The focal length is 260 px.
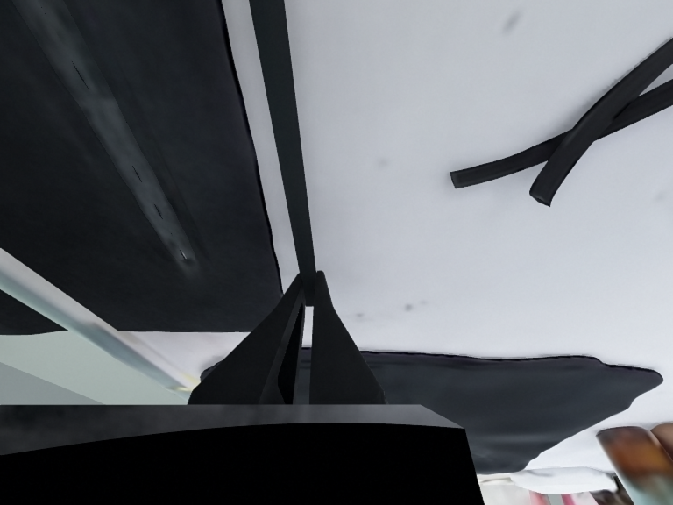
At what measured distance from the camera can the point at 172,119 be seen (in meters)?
0.104

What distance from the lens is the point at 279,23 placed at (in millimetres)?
62

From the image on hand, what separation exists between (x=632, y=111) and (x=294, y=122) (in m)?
0.122

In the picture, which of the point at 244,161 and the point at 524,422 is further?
the point at 524,422

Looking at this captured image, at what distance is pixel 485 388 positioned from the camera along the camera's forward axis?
28.7cm

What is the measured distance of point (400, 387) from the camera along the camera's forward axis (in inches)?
11.16

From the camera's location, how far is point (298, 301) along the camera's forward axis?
0.382 ft

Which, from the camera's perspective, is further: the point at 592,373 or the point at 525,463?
the point at 525,463

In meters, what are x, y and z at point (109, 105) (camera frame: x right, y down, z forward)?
(-0.088, -0.057, 0.100)

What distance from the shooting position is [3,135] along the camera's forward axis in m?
0.109

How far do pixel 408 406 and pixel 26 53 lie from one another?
0.509 feet

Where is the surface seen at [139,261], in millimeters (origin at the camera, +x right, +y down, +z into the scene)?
(-124, 6, 162)

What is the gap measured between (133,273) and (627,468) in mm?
688

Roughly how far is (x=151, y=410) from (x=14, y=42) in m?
0.144

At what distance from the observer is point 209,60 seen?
90mm

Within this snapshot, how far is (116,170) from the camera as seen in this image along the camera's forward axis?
119 mm

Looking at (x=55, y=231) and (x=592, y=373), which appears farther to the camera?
(x=592, y=373)
